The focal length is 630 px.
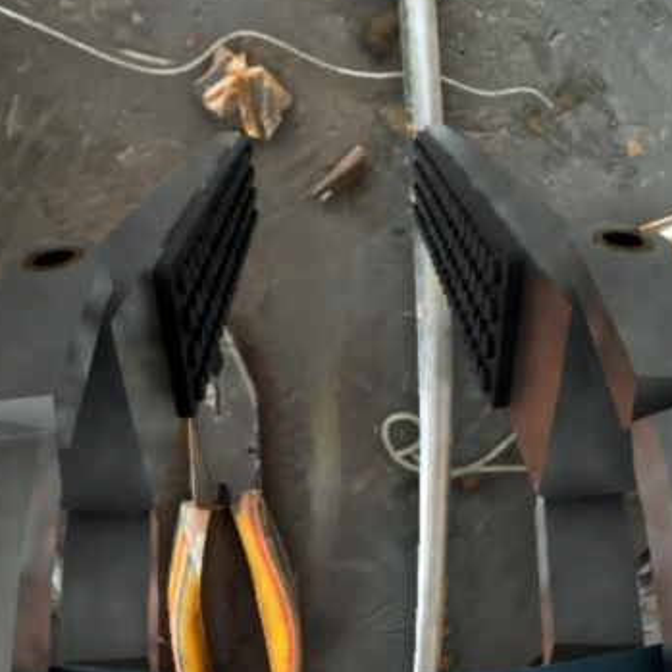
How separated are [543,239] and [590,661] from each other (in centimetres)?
5.1

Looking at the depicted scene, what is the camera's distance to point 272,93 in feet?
0.711

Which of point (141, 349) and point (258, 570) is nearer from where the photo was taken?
point (141, 349)

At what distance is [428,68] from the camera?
223 millimetres

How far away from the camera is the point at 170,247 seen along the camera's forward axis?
7.0 centimetres

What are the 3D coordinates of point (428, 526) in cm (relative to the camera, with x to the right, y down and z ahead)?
(4.0, 8.3, 26.6)

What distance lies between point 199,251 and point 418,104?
17.6 centimetres

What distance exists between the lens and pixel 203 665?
250 millimetres

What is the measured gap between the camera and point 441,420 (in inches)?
9.93

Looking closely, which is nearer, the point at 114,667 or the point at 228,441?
the point at 114,667

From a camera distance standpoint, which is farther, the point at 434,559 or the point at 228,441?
the point at 434,559

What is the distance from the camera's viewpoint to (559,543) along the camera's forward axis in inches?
2.26

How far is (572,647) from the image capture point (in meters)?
0.047

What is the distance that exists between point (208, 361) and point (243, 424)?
16.3 cm

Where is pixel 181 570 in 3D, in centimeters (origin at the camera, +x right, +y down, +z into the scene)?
(-6.1, 9.5, 23.8)

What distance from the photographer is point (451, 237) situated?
0.091 metres

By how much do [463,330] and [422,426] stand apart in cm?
17.6
